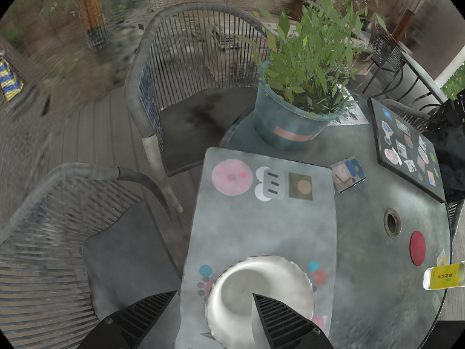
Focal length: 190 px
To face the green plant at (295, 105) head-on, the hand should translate 10 cm to the right and 19 cm up.
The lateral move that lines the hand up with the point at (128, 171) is 23 cm to the left.
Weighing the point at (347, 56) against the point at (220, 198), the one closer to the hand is the point at (220, 198).
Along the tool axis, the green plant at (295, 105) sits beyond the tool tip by 15 cm.
